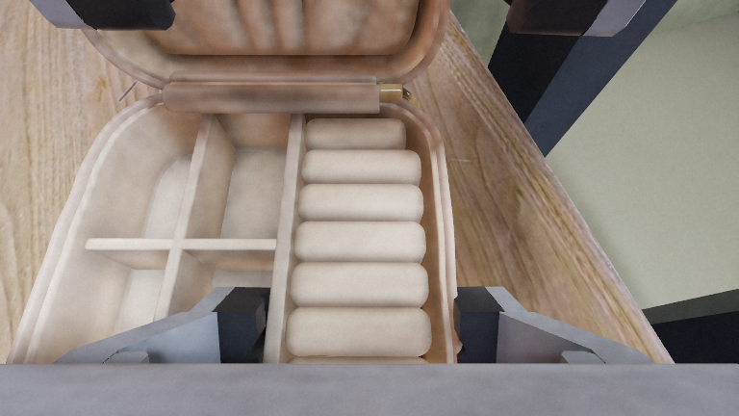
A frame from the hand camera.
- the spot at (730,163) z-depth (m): 1.276
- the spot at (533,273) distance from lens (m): 0.224
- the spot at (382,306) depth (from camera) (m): 0.091
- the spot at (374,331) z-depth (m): 0.085
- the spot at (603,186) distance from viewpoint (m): 1.235
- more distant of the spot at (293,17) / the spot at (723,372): spot at (293,17)
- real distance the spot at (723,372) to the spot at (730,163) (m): 1.758
